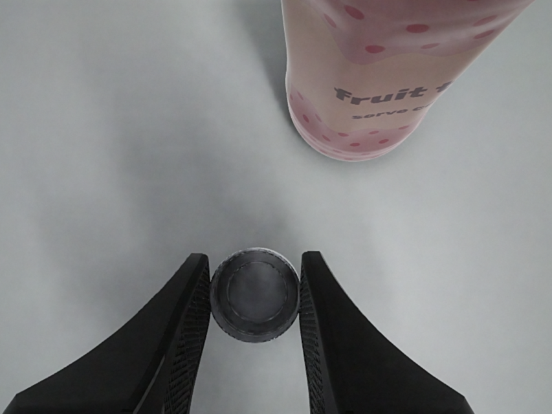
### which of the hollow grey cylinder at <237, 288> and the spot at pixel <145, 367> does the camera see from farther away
the hollow grey cylinder at <237, 288>

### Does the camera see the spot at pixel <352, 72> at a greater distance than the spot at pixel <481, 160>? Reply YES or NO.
NO

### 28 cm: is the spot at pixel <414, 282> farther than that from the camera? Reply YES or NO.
NO

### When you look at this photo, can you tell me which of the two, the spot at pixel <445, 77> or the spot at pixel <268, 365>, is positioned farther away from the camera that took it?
the spot at pixel <268, 365>

